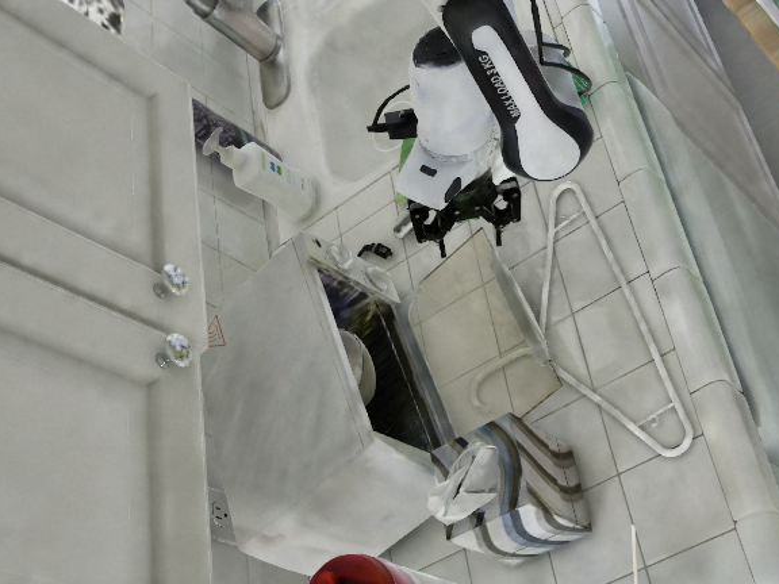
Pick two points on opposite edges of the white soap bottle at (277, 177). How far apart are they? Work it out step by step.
True span ≈ 6.5 cm
Opposite edges: (264, 200), (285, 164)
Span in pixels = √((285 − 264)² + (200 − 164)²) = 42 px
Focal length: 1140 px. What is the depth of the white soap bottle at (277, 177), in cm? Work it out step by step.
Depth = focal length × true span ÷ span in pixels = 1140 × 6.5 ÷ 42 = 176.4 cm
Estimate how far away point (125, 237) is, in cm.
104.6
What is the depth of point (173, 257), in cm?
108.4
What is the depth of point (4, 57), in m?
1.026
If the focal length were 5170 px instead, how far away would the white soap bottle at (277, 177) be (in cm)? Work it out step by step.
Depth = focal length × true span ÷ span in pixels = 5170 × 6.5 ÷ 42 = 800.1 cm
